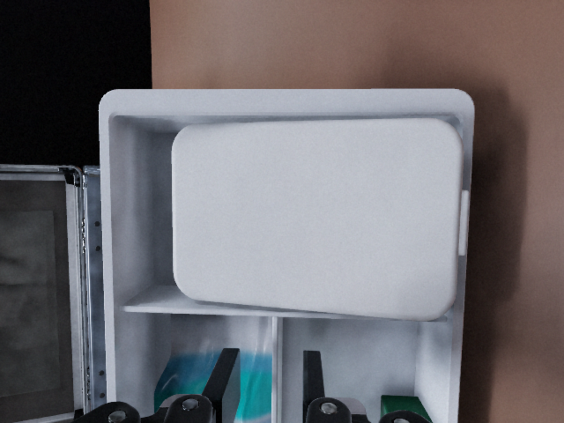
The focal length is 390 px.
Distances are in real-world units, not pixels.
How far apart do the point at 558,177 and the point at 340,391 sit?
0.434 ft

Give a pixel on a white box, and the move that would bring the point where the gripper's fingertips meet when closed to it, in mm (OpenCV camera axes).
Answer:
(357, 211), offset (32, -64, -12)

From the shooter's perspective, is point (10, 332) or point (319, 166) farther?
point (10, 332)

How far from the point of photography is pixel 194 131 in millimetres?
154

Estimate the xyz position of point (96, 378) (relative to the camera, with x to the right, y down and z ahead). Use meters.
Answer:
(-0.163, 0.147, 0.340)

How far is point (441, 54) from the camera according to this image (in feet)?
0.56

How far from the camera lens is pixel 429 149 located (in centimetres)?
13.4

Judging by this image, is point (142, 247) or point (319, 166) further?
point (142, 247)

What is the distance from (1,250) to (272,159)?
30.8 cm

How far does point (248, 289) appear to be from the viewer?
15.4 cm

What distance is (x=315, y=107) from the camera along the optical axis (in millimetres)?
145

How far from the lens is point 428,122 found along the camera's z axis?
0.13 metres

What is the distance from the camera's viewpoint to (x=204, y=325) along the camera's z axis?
17.7cm

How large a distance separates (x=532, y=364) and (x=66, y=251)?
0.36 meters

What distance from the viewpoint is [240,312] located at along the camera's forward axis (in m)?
0.16

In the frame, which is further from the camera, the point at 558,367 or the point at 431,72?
the point at 431,72

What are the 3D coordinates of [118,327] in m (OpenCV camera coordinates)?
(-0.067, 0.048, 0.160)

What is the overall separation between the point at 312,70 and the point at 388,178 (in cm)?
14.1
